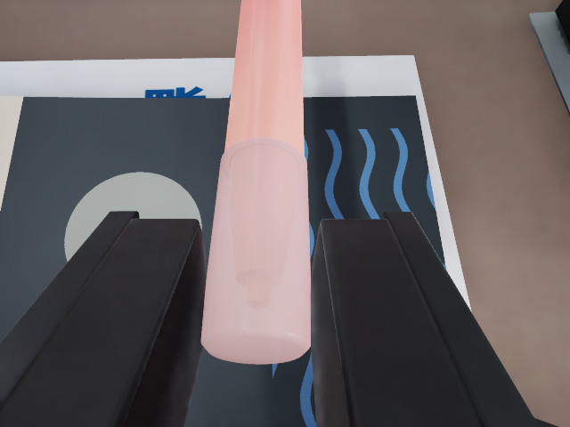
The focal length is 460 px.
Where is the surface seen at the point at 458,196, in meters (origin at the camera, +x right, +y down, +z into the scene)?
(0.087, -0.009, 0.229)

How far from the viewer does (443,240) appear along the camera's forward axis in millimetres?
184

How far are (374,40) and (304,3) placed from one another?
0.050 meters

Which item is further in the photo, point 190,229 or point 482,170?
point 482,170

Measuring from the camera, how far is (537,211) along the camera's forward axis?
228 millimetres

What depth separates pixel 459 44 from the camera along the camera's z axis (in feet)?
0.888

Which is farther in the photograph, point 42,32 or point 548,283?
point 42,32

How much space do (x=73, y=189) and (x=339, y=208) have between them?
3.90 inches

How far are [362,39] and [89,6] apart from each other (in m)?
0.163

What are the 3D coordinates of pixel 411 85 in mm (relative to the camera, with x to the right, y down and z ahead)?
(60, -60, 214)

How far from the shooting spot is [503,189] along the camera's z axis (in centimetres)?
23.2

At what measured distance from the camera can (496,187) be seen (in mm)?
232

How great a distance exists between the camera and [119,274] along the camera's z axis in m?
0.058

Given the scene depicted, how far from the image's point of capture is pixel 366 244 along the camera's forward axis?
0.065 meters

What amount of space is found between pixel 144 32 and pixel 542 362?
266 millimetres

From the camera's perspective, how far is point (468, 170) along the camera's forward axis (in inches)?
9.28

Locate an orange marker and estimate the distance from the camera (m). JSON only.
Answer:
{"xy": [260, 108], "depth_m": 0.079}

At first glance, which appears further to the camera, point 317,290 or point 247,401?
point 247,401
